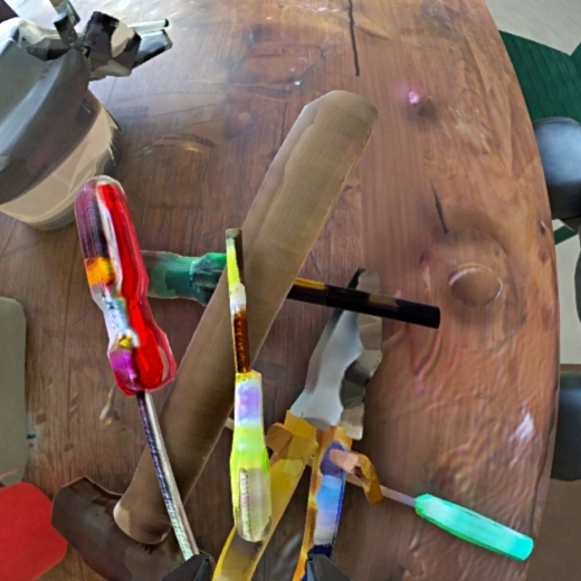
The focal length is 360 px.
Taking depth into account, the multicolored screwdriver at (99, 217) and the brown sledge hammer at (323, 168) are 9.3 centimeters apart.
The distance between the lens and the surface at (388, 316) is 14.1 centimeters.
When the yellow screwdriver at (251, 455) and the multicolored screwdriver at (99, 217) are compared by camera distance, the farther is the multicolored screwdriver.
